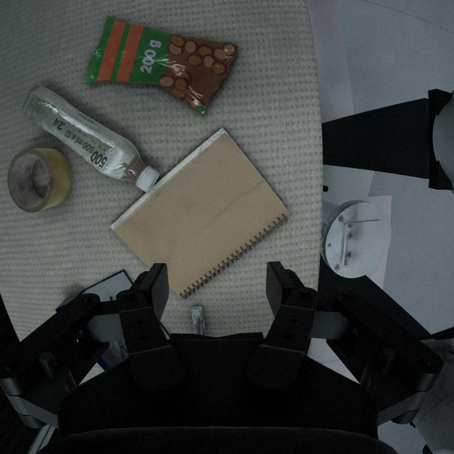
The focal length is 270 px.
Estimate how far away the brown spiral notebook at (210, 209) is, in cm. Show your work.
True span ≈ 20.3 cm
Edge pixels: (145, 263), (257, 171)
Span in the image = √((257 − 145)² + (263 − 171)²) = 145 px
Distance from the camera = focal length × true span / span in the image = 270 × 20.3 / 145 = 37.8 cm
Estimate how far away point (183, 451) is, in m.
0.02
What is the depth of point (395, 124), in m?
0.44
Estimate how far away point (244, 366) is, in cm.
6.8
